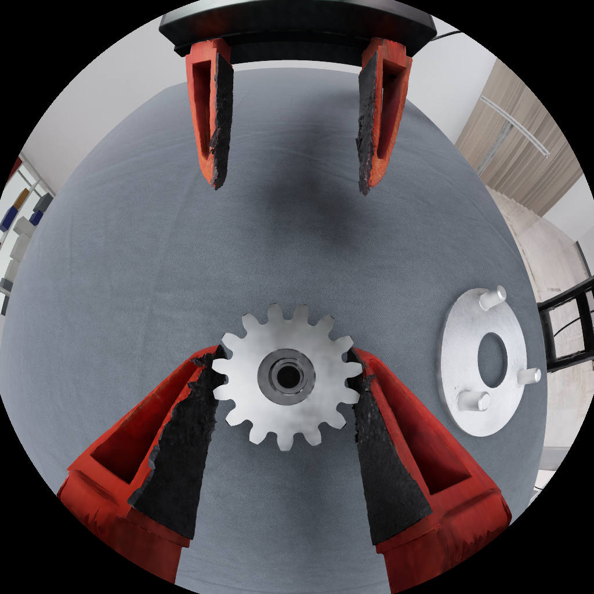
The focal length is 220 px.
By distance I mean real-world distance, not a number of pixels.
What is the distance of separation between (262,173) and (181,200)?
0.090 metres

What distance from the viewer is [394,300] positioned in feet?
0.505

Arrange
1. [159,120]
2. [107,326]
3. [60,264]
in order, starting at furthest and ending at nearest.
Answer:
[159,120] → [60,264] → [107,326]

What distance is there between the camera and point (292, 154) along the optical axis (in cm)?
21.8

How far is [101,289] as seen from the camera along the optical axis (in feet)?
0.494

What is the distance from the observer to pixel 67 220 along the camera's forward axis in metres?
0.191

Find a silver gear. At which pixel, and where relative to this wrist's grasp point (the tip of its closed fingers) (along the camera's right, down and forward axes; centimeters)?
(329,353), offset (1.2, -0.9, -1.9)

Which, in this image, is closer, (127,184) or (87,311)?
(87,311)

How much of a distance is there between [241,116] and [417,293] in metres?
0.375

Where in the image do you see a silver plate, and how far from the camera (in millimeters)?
(466, 399), 109 millimeters

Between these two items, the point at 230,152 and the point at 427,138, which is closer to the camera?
the point at 230,152

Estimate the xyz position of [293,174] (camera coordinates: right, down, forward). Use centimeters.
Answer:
(-0.3, -12.8, 20.2)

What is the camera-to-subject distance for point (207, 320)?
145 mm

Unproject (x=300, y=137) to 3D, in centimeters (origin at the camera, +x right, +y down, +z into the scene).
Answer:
(0.4, -21.5, 23.5)

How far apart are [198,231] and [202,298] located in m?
0.066

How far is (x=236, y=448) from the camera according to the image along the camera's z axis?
11.4 centimetres

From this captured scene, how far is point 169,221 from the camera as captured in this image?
0.178 m

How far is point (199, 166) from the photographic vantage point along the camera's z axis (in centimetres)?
21.0

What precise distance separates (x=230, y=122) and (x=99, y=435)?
24.8 centimetres
